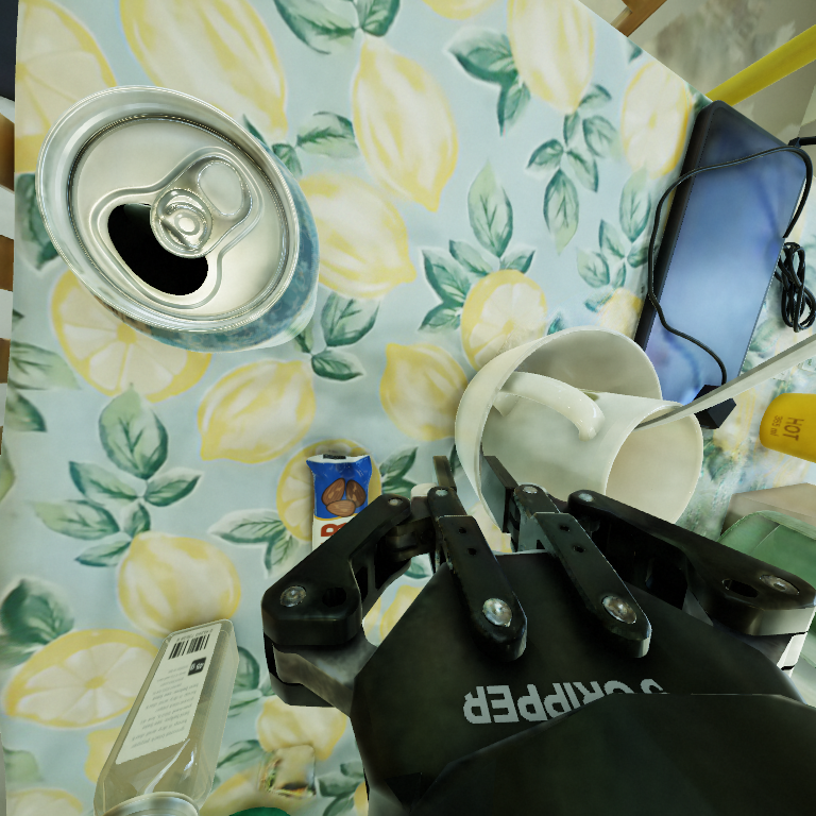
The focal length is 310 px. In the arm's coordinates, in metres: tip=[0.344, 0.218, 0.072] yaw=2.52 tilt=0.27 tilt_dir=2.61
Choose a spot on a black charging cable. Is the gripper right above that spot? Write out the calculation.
Black charging cable: pixel (795, 142)
Spot straight below the gripper: (416, 433)
Error right in the image ~ 0.355 m
Error up in the image ~ 0.236 m
Image right, in the arm's axes = (cos(yaw), sin(yaw)) = (cos(2.52), sin(2.52)) = (-0.813, 0.582)
Image up, in the arm's axes = (-sin(yaw), cos(yaw)) = (-0.582, -0.813)
Move = error right * image right + error up * image up = 0.355 * (-0.813, 0.582) + 0.236 * (-0.582, -0.813) = (-0.426, 0.015) m
New position = tip + move = (0.344, 0.218) + (-0.426, 0.015) = (-0.082, 0.233) m
Distance to move = sqrt((-0.426)**2 + 0.015**2) = 0.426 m
Lined up (within 0.02 m)? 0.426 >= 0.02, so no
